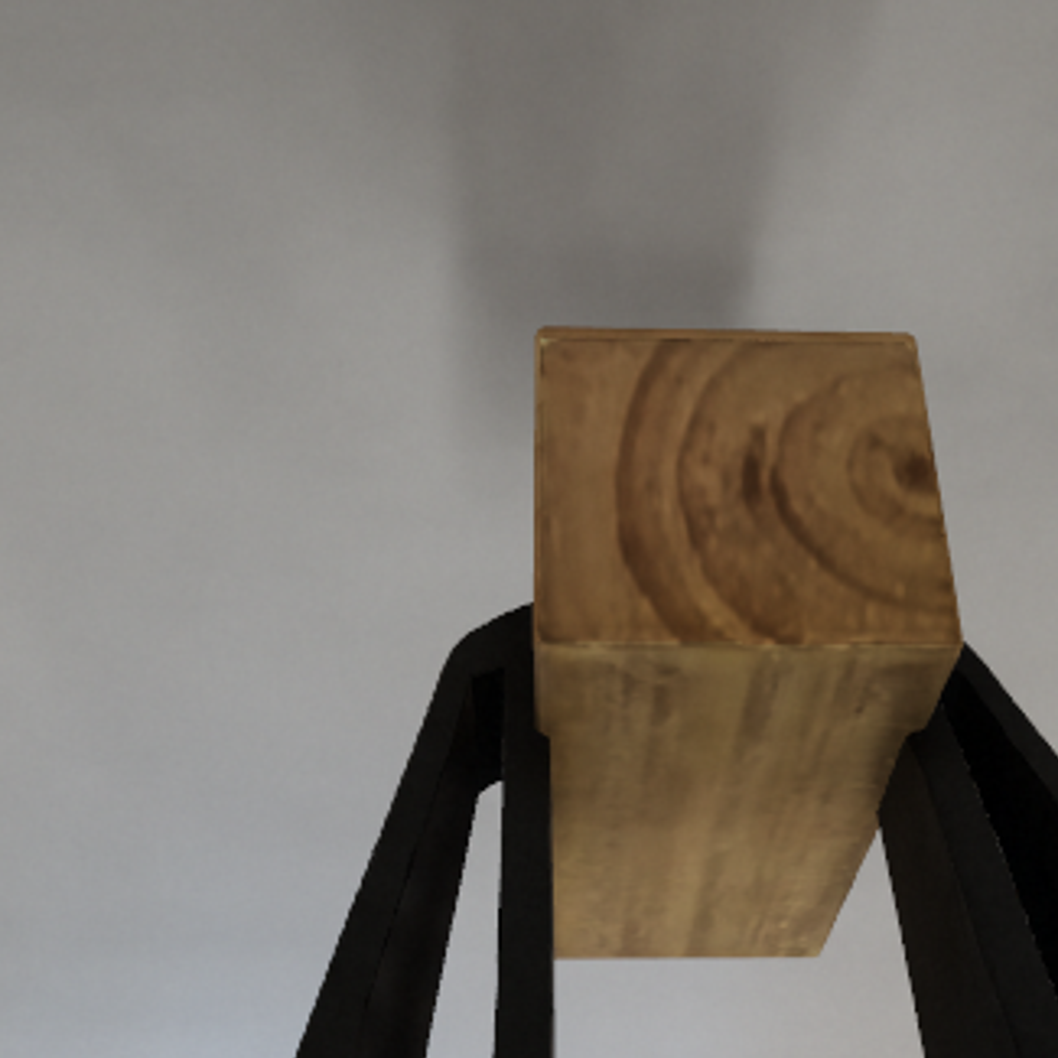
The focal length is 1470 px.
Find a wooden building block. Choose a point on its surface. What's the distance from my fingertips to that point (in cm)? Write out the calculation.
Where the fingertips would meet: pixel (705, 666), depth ≈ 12.6 cm
Wooden building block: pixel (795, 603), depth ≈ 10.0 cm
Ahead = object depth - fingertip depth = 10.0 - 12.6 = -2.6 cm
Right of the fingertips ≈ 0.5 cm
Down from the fingertips ≈ -0.3 cm
Total distance = sqrt(ahead^2 + right^2 + down^2) = sqrt((-2.6)^2 + 0.5^2 + (-0.3)^2) = 2.7 cm
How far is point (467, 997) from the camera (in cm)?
35.2
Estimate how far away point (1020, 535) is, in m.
0.196
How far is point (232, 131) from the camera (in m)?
0.141
